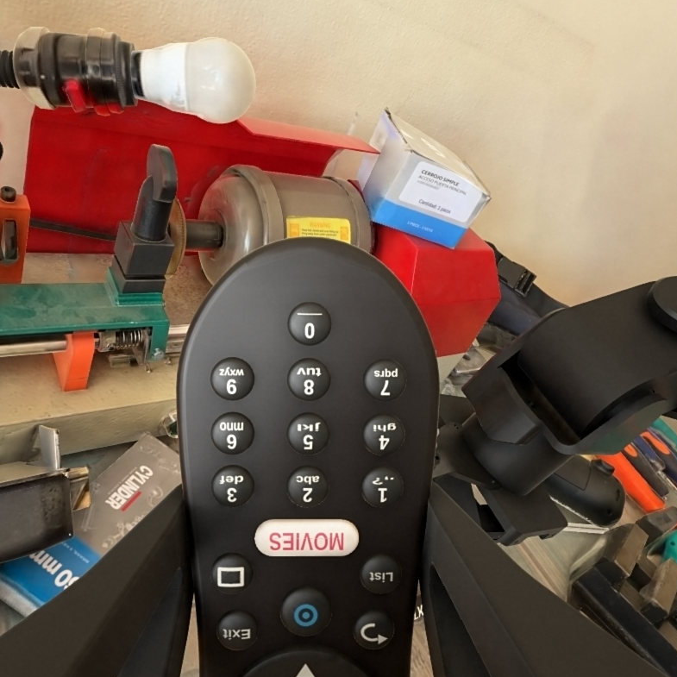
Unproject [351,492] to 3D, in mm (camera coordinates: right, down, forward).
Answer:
(2, 27, 97)

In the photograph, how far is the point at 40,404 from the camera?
1.136ft

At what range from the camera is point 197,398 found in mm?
93

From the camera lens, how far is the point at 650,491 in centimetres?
61.9

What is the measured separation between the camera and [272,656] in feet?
0.33

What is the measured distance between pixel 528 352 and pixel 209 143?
304 mm

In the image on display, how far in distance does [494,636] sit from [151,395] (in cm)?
35.4

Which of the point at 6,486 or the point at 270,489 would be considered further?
the point at 6,486

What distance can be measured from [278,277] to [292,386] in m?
0.02

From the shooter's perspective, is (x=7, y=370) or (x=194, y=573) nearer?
(x=194, y=573)

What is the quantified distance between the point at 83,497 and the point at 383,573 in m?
0.25

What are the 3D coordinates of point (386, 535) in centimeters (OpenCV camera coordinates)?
(0.8, 3.4, 9.8)

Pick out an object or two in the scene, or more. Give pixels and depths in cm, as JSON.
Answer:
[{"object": "carton box", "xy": [404, 178], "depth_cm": 44.0}, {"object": "black remote control", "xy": [311, 533], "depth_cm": 9.6}]

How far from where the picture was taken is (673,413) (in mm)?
347

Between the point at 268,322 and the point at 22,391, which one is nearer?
the point at 268,322

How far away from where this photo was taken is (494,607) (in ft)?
0.22

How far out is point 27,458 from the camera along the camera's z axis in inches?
14.12

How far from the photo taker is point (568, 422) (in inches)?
12.24
